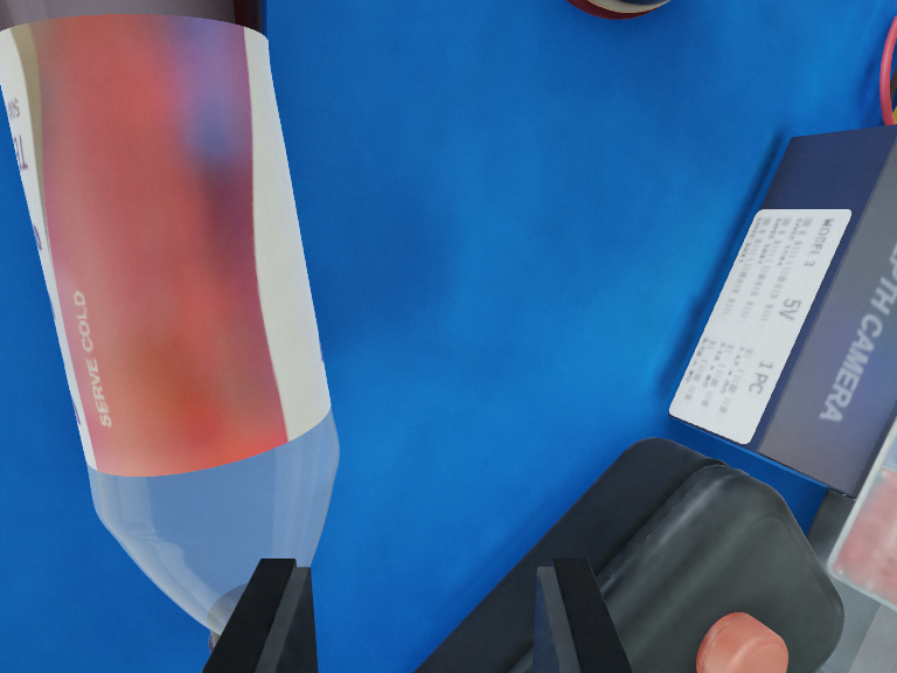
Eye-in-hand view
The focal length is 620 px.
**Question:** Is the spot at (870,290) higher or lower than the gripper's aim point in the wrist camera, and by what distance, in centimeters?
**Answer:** 3.4 up

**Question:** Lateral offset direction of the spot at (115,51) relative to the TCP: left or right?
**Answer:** left

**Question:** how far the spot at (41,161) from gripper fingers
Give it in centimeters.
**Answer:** 12.4

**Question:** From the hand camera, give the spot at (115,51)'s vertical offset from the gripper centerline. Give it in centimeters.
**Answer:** 10.7 up

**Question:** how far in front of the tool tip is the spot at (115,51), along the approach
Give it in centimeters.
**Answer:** 3.7

